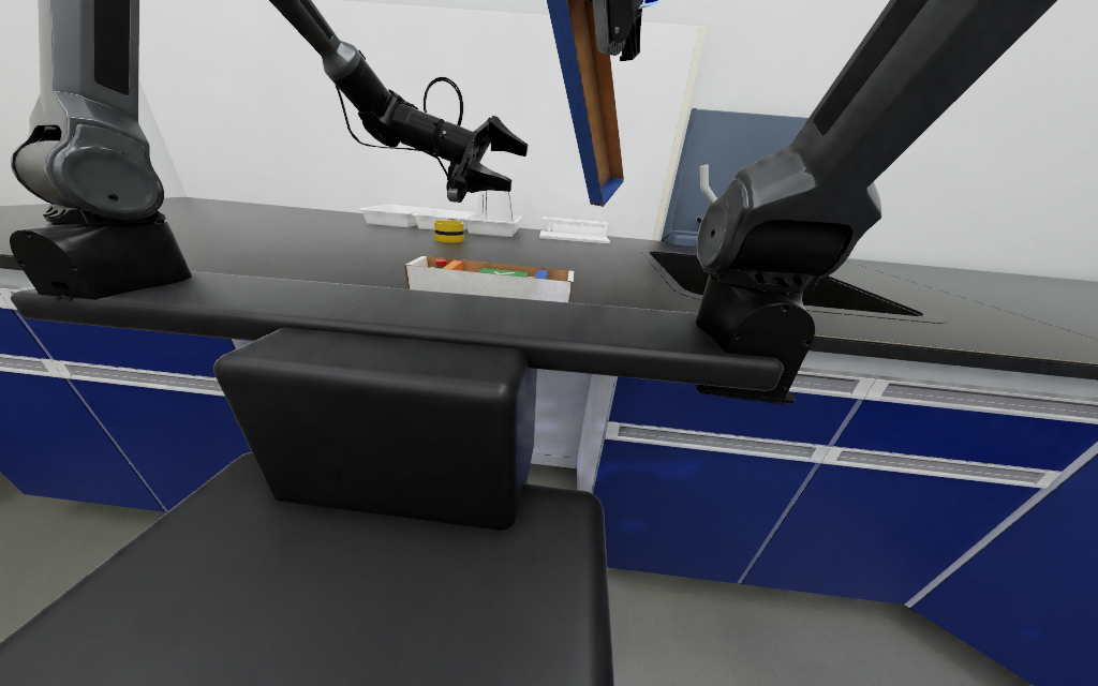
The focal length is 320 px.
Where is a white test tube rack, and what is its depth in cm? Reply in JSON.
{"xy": [589, 236], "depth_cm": 114.7}
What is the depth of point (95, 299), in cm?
28.5
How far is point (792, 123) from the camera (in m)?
1.034
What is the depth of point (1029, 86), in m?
0.960
